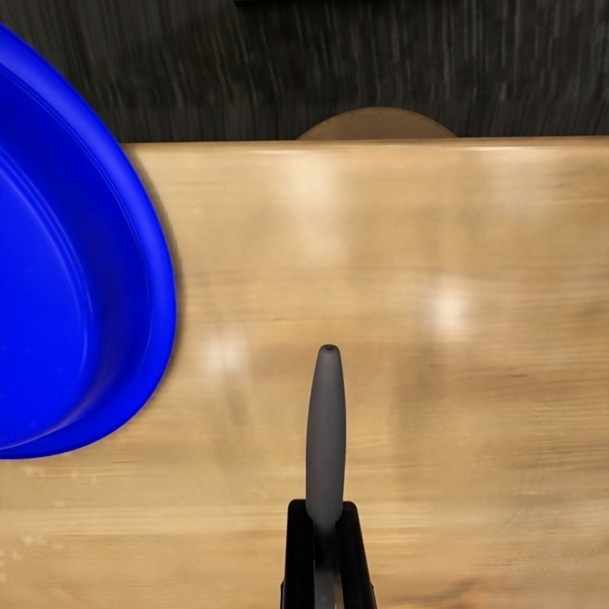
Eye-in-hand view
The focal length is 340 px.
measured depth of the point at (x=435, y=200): 5.6 in
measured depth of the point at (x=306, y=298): 6.3 in
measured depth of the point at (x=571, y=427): 7.6 in
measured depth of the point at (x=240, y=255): 6.0 in
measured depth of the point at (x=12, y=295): 5.2 in
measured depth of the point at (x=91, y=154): 5.2 in
